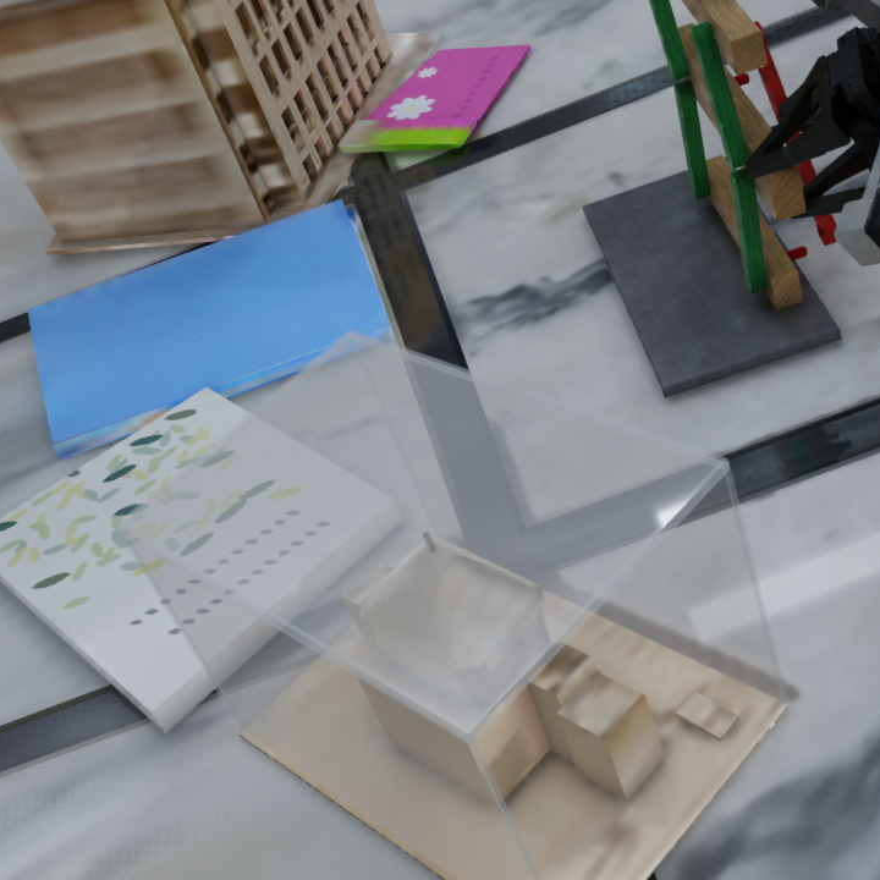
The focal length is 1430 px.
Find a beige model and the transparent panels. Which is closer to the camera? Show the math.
Beige model: at (406, 848), depth ≈ 78.3 cm
Transparent panels: at (424, 575), depth ≈ 67.5 cm
Depths: 67.5 < 78.3
Closer: transparent panels
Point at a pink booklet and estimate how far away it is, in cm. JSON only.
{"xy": [441, 104], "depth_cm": 147.4}
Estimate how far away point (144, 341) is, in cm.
126.9
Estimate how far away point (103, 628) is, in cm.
97.5
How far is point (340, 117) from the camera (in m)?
1.49
